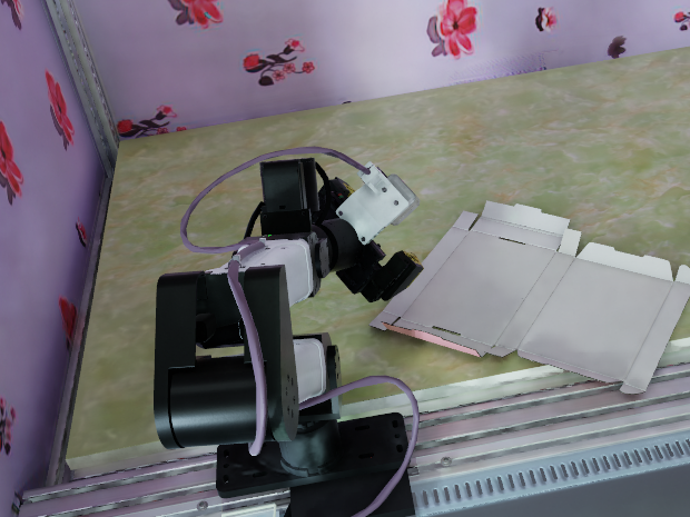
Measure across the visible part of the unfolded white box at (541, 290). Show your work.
Actual size ~ 33.8 cm
Endpoints: (424, 259), (675, 327)
Apparent size = sqrt((675 - 424)**2 + (327 - 259)**2) = 260 px
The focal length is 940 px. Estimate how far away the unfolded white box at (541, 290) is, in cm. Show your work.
Depth = focal length * actual size / apparent size = 940 * 33.8 / 260 = 122.2 cm
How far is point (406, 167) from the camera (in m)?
1.45
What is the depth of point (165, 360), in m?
0.65
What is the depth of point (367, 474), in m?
0.96
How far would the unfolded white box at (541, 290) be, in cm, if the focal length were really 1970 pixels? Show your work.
Depth = focal length * actual size / apparent size = 1970 * 33.8 / 260 = 256.1 cm
